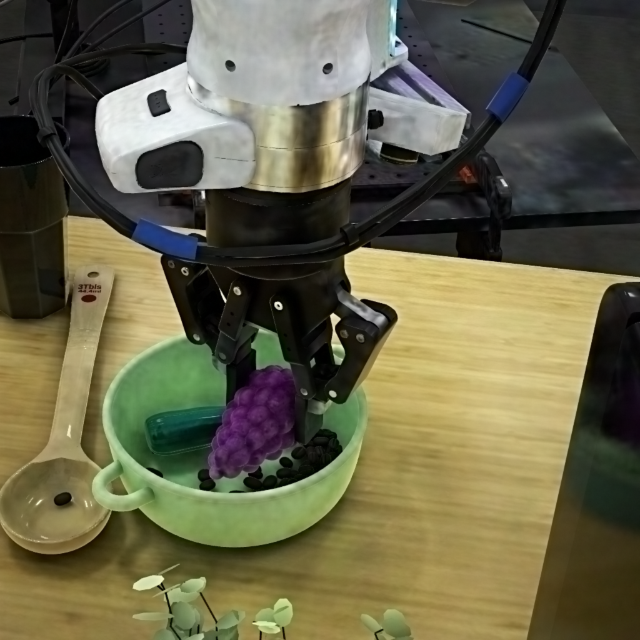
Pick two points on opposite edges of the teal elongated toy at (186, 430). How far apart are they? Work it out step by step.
Actual size ≈ 2.6 cm
Edges: (184, 409), (189, 451)
Apparent size = √((189 − 184)² + (451 − 409)²) = 42 px
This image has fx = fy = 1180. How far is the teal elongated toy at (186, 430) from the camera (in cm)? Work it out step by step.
Distance from the camera = focal length × actual size / apparent size = 1180 × 2.6 / 42 = 73.0 cm
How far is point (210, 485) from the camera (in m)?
0.708
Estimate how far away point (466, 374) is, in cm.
81.6
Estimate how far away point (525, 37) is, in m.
1.367
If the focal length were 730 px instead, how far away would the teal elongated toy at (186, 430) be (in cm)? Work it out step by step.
Distance from the camera = focal length × actual size / apparent size = 730 × 2.6 / 42 = 45.2 cm
